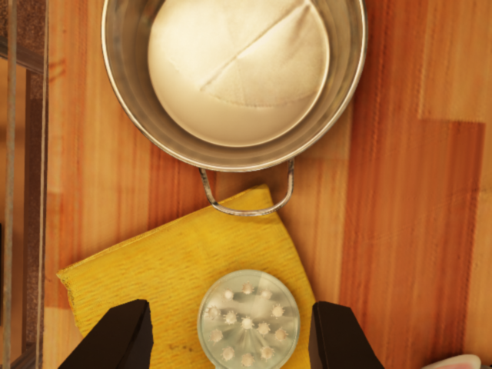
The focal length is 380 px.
Is my end effector aligned on the spot at pixel 257,68 inside 3.8 centimetres?
A) Yes
B) No
B) No
Tell me how far into the scene the silver metal pot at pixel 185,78 sits, measured from the camera.
A) 16.8 centimetres
B) 10.0 centimetres
A) 16.8 centimetres
Distance-wise, which is closer to the fingertips: the spot at pixel 239,132 or the light blue brush?
A) the spot at pixel 239,132
B) the light blue brush
B) the light blue brush
